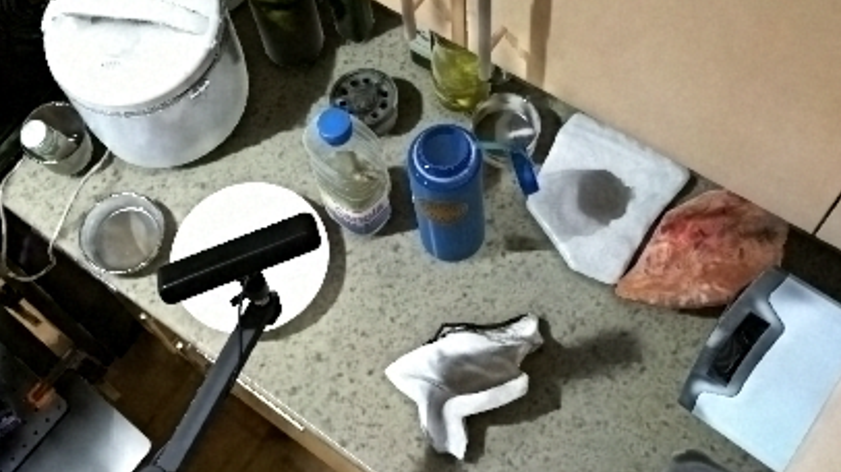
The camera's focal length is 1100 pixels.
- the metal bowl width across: 0.13 m
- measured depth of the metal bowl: 1.67 m
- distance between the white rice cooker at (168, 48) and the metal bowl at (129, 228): 0.31 m
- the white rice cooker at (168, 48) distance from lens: 1.51 m
